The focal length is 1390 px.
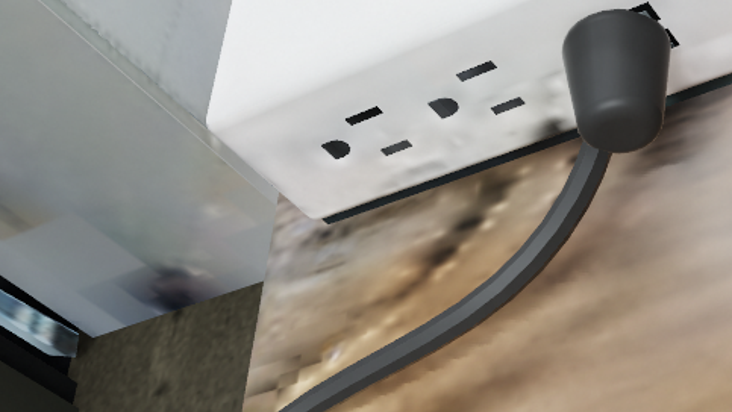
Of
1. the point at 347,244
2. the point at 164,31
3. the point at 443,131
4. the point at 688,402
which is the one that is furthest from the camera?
the point at 164,31

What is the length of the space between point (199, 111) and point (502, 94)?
4.220ft

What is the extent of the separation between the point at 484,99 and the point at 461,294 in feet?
0.143

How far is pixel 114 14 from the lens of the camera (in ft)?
4.892

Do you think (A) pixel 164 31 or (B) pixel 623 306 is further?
(A) pixel 164 31

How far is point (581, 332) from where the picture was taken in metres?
0.285

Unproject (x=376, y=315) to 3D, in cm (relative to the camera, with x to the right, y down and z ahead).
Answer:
(0.2, 2.6, 32.4)

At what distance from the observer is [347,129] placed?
0.318m

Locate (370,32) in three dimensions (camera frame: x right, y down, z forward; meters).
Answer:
(0.001, -0.038, 0.302)

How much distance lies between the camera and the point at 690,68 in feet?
0.956

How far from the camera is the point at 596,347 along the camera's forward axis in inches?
11.04

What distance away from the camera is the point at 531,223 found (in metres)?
0.310

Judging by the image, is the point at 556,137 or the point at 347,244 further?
the point at 347,244

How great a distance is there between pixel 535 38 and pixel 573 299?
5.5 centimetres

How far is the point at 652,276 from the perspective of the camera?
282mm

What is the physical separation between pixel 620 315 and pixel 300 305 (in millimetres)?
90

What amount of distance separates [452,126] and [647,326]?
67 mm

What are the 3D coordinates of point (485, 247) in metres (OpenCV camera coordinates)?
(0.027, 0.009, 0.314)

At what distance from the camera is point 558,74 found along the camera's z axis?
29.7 cm

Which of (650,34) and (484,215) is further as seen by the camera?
(484,215)

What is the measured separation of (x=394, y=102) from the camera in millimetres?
309

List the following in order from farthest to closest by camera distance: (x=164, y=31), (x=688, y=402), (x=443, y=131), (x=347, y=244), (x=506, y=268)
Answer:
(x=164, y=31)
(x=347, y=244)
(x=443, y=131)
(x=506, y=268)
(x=688, y=402)

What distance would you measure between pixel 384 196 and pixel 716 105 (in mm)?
83
